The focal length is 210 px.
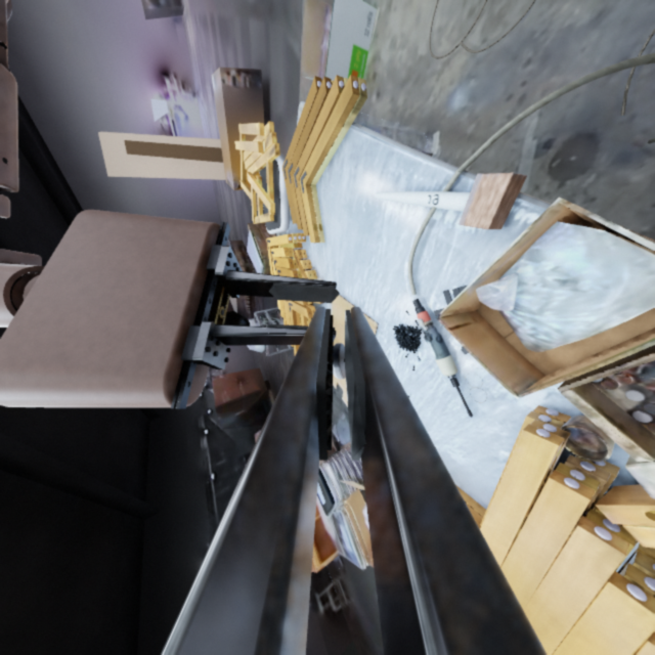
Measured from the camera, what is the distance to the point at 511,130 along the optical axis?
2.981 feet

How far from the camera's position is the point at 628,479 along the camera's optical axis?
35.1 cm

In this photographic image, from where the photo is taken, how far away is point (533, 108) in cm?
39.5

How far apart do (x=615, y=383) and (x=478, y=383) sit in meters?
0.227

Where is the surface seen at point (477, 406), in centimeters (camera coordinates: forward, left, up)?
(54.8, -39.7, -21.0)

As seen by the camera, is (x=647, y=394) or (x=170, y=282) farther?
(x=647, y=394)

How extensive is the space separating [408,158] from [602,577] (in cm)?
90.7

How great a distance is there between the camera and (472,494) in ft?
2.044

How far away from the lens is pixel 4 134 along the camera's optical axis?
0.177 metres

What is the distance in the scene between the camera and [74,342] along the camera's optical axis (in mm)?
122

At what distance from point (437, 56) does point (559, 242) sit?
1503mm

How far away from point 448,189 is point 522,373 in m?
0.423

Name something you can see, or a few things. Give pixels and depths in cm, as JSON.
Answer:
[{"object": "wooden mallet", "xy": [486, 193], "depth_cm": 38.8}]

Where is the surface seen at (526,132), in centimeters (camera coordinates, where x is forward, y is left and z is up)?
(87.1, -83.8, 82.0)

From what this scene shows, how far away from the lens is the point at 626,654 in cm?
32.3

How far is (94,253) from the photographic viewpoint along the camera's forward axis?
14.3cm

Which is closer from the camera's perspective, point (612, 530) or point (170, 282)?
point (170, 282)
